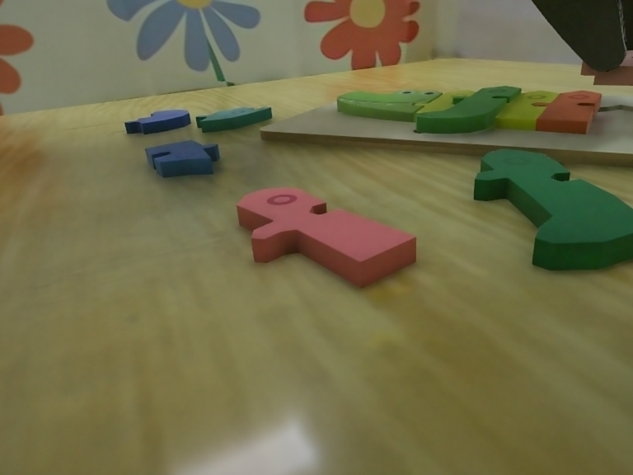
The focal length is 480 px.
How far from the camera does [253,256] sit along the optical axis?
0.14 meters

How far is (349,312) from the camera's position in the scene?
0.353 ft

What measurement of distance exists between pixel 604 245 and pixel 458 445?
0.223 feet

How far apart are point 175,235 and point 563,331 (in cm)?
11.5

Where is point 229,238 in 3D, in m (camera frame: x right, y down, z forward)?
(-0.027, 0.000, 0.150)

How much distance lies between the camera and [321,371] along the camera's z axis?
9.0 centimetres

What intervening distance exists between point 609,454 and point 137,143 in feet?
0.93

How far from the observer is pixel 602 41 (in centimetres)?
18.3

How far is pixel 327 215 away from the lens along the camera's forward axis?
141 mm

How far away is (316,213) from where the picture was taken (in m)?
0.15

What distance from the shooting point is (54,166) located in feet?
0.84

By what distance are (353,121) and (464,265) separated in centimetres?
16.7

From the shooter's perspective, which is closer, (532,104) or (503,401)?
(503,401)

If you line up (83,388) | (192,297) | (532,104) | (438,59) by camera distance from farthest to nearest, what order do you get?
(438,59), (532,104), (192,297), (83,388)

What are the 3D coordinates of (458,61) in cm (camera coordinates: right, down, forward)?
(17.4, -21.5, 58.5)

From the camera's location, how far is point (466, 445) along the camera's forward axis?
72 mm

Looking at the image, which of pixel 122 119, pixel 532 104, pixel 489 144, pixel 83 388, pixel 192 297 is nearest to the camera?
pixel 83 388

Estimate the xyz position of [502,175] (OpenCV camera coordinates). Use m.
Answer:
(0.063, -0.021, 0.161)

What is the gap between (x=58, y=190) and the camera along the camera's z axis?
21.4cm

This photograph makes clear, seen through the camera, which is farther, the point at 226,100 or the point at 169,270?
the point at 226,100

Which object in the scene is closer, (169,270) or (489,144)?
(169,270)

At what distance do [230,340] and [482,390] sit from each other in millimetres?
51

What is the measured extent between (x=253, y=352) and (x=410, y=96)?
23.3 cm
